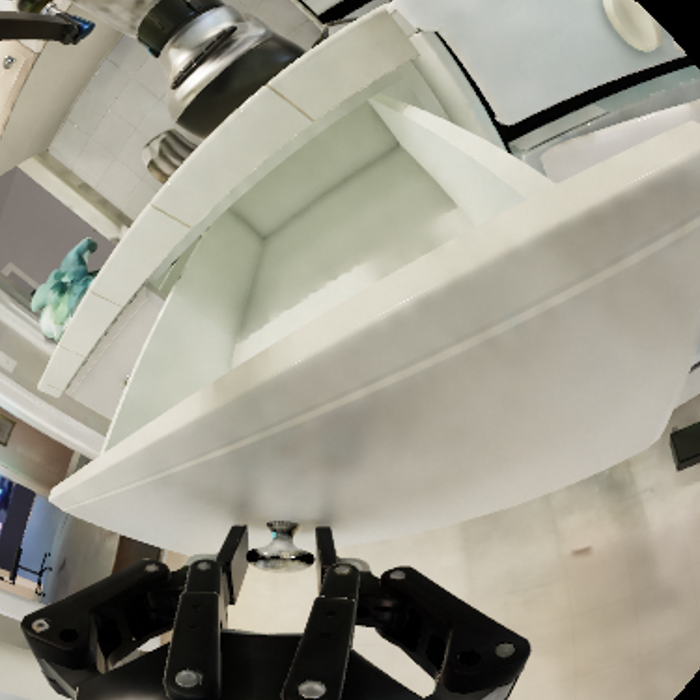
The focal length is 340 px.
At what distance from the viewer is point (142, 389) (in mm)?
250

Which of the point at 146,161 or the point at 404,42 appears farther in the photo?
the point at 146,161

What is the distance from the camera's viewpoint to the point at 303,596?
87.2cm

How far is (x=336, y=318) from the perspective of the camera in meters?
0.069

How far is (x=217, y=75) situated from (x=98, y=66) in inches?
29.47

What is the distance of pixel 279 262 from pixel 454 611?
1.459 ft

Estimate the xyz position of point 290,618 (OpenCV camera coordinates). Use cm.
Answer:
(-16.3, 85.6, 83.6)

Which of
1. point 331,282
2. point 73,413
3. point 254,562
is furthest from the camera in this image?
point 73,413

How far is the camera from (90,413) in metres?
1.312

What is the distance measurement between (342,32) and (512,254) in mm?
261

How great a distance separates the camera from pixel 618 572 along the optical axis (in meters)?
0.474

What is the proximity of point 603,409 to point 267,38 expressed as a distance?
0.390 metres

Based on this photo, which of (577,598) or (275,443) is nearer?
(275,443)

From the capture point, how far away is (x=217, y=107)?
0.263 m

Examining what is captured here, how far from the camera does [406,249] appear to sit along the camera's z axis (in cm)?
28.9

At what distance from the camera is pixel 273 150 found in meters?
0.253

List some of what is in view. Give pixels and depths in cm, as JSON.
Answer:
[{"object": "drawer", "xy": [364, 368], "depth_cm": 6.7}]

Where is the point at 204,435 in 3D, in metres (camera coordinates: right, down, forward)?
(-0.040, 0.024, 0.085)
